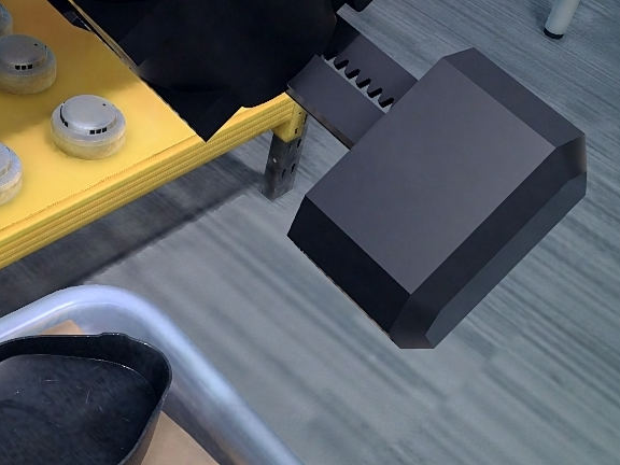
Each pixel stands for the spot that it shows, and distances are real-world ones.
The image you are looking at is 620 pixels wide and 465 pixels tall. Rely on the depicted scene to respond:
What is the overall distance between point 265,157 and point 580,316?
1.891 ft

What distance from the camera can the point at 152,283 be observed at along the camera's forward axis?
1448 mm

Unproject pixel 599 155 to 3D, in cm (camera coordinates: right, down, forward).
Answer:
(54.2, -14.4, 188.4)

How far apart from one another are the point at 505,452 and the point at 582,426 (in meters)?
0.136

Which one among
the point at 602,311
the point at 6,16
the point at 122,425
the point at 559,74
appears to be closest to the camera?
the point at 122,425

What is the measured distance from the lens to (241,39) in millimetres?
213

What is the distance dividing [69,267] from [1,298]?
0.110 m

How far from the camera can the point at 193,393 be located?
2.351ft

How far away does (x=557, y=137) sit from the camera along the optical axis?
0.704ft

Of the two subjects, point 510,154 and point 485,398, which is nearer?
point 510,154

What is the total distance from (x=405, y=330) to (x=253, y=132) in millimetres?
1237

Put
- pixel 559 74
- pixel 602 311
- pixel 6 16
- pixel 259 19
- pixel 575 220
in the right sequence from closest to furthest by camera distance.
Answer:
pixel 259 19, pixel 6 16, pixel 602 311, pixel 575 220, pixel 559 74

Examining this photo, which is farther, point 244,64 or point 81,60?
point 81,60

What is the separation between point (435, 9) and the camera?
2.145 m

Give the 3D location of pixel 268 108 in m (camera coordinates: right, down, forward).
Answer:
(-0.059, -0.178, 1.427)

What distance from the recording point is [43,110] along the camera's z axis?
1.327 meters

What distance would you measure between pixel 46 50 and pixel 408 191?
1.238 m

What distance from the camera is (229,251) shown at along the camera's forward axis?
4.999ft

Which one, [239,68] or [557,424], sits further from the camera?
[557,424]

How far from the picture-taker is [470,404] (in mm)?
1407

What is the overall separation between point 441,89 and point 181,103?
2.36 inches

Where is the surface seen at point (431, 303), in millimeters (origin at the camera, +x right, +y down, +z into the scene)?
(26, 15, 211)

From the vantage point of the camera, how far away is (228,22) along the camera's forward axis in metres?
0.206
